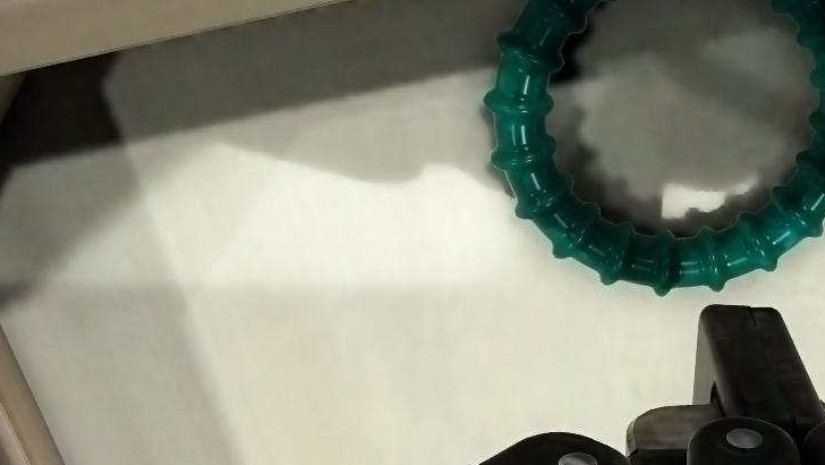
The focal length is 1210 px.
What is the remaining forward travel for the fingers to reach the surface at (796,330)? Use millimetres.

The surface at (796,330): 43 mm.

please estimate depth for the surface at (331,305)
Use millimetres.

Close to 218 mm.

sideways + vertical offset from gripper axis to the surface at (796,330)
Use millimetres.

Go 19 mm to the right and 15 mm down.

